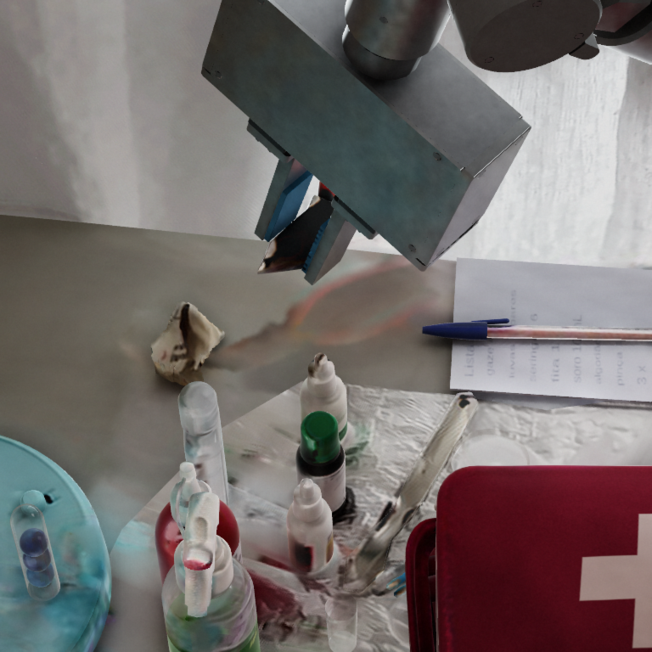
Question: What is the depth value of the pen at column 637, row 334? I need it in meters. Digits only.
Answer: 1.26

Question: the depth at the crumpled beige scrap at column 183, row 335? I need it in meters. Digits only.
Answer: 1.26

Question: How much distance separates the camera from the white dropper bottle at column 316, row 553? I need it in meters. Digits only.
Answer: 1.16

